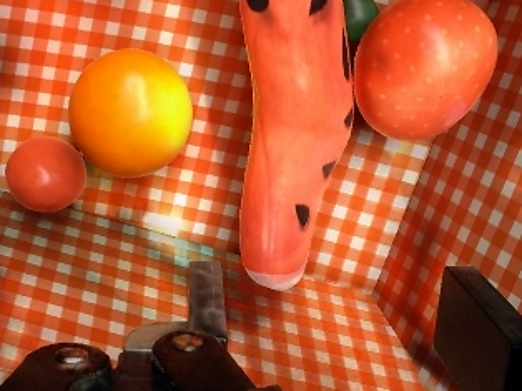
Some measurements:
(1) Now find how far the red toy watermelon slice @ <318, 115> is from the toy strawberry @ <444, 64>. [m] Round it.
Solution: Roughly 0.04 meters in a straight line.
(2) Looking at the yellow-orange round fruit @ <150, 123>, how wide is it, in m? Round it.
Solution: I'd put it at 0.05 meters.
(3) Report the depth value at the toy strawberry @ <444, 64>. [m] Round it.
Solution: It's roughly 0.22 meters from the lens.
